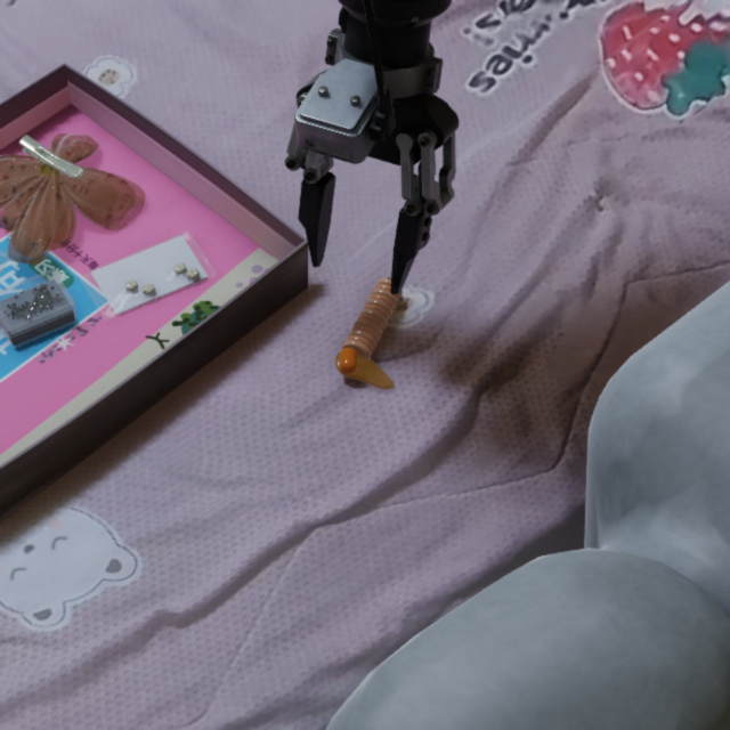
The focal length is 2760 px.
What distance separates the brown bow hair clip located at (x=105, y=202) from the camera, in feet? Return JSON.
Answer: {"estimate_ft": 5.8}
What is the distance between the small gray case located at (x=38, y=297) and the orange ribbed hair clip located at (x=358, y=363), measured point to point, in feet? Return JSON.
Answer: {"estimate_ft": 0.7}
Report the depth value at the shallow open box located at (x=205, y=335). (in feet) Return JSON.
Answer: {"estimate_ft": 5.5}
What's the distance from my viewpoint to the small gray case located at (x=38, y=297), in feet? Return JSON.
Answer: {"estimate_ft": 5.6}
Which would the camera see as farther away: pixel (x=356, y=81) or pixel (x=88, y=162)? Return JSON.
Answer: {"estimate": "pixel (x=88, y=162)"}
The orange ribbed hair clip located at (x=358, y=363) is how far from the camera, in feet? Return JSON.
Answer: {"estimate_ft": 5.5}
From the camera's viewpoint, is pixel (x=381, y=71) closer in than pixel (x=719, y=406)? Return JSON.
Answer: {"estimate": false}
